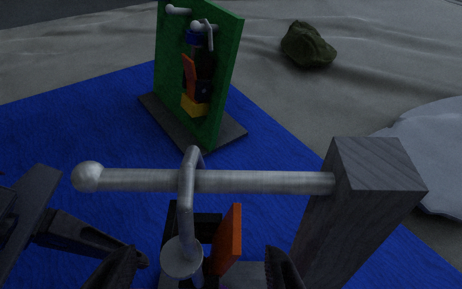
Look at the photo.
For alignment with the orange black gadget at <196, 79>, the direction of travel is left.
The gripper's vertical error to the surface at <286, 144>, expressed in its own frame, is 0.086 meters down.
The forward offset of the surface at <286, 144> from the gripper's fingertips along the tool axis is 0.293 meters.
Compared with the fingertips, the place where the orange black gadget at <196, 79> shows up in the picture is higher.
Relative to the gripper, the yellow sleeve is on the left.
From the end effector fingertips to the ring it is 0.266 meters.
